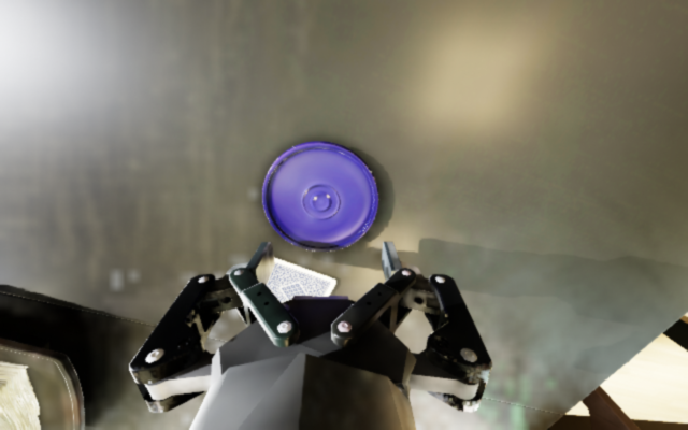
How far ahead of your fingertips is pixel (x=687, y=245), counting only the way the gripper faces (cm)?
0.6 centimeters
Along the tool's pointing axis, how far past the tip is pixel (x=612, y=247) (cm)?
0.6 centimeters
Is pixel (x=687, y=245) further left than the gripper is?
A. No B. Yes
A
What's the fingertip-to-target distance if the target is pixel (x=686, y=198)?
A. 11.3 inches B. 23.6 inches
A
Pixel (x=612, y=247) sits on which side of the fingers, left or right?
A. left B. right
B
